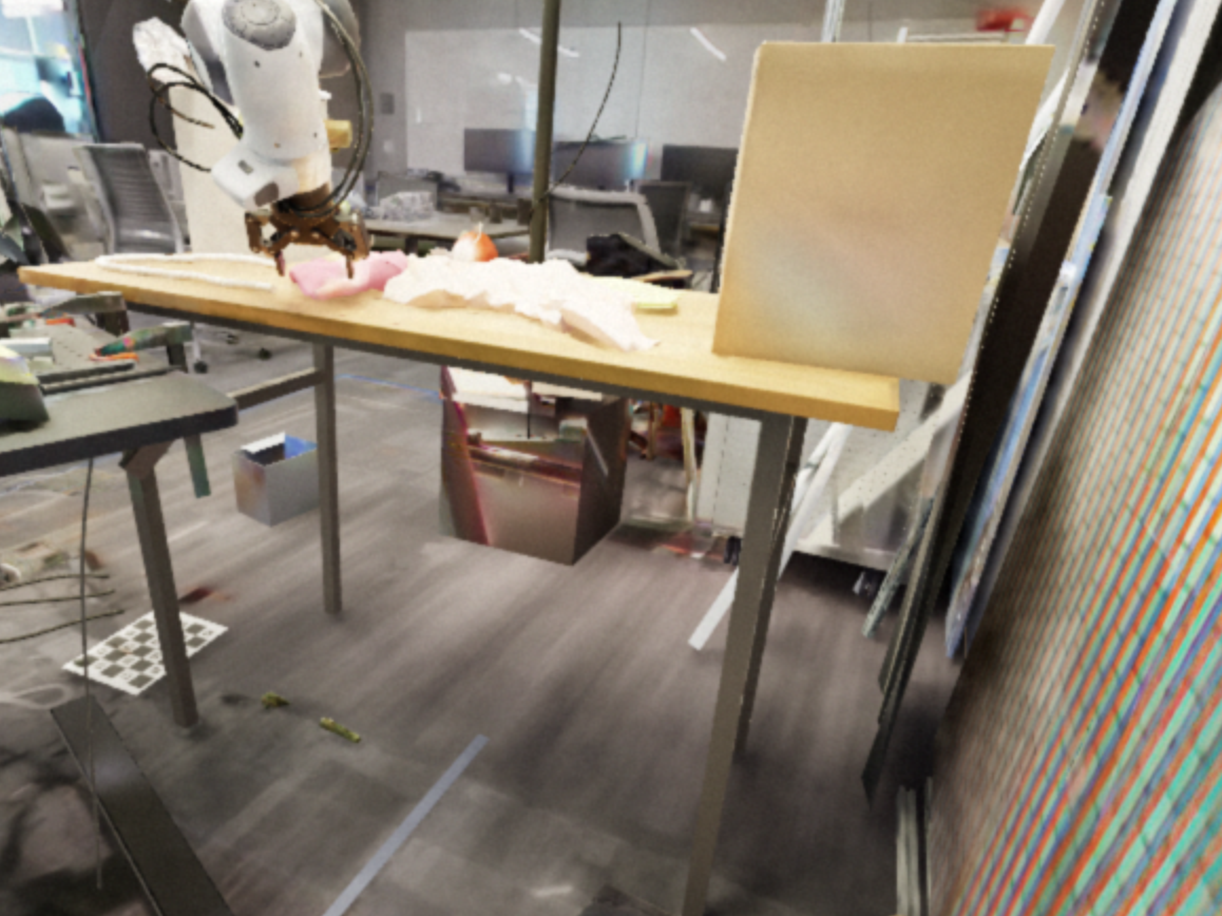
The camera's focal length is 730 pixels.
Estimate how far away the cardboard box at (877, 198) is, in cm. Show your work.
Physical size: about 26.1 cm
Endpoints: (734, 179), (1004, 215)
Size in the image = sqrt((1004 - 734)^2 + (215 - 179)^2) = 272 px
Distance from the camera = focal length * physical size / size in the image = 730 * 26.1 / 272 = 70.0 cm
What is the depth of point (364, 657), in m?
1.693
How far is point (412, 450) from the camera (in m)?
2.908
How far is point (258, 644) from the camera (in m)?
1.711
